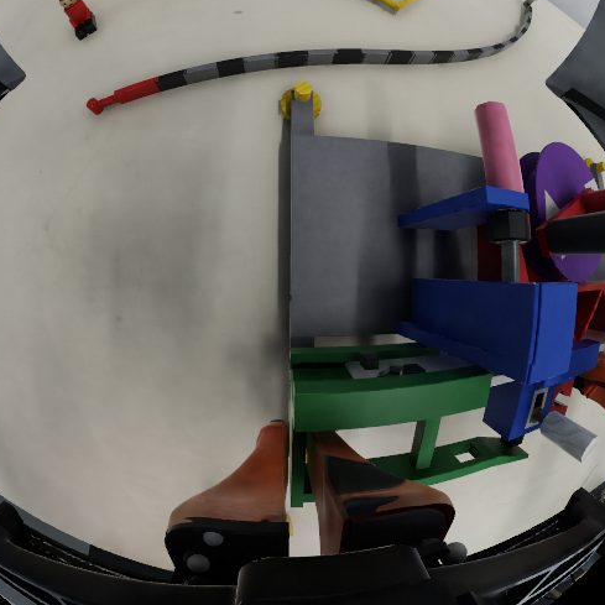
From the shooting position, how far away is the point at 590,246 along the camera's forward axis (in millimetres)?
69

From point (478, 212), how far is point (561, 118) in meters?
0.234

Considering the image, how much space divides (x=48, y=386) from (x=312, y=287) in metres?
0.195

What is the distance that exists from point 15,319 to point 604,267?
46.8cm

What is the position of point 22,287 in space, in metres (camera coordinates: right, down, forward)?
(-0.193, -0.003, 0.141)

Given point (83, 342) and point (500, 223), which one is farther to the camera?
point (83, 342)

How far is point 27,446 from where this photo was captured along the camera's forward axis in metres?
0.152

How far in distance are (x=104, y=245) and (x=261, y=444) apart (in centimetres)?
14.1

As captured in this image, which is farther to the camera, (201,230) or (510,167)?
(201,230)

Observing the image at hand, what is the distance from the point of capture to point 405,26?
0.144 meters

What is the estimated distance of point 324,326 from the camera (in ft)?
0.465

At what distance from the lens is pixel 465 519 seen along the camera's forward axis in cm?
19.2

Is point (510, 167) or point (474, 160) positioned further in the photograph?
point (474, 160)

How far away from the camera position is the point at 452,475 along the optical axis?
0.111m

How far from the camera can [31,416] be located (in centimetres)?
15.0

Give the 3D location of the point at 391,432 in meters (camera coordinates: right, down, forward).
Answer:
(0.057, 0.083, 0.172)

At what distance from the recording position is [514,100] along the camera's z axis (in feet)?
0.517
